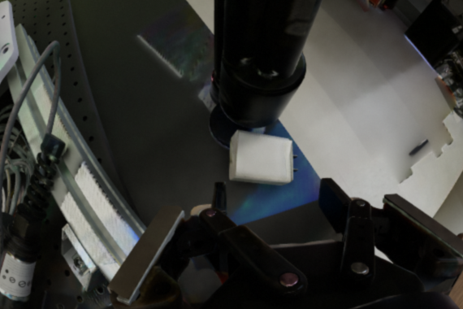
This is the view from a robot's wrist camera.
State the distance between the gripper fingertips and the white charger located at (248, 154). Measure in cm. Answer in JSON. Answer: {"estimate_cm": 3.5}
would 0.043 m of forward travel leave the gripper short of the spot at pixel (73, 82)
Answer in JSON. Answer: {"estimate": true}
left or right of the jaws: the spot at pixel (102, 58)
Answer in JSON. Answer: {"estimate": "left"}
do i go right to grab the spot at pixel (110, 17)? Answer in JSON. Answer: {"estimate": false}
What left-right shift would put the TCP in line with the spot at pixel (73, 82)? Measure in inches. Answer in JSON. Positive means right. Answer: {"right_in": -7.9}
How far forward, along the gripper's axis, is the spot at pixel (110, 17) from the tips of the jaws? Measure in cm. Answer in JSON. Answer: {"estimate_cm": 17.7}
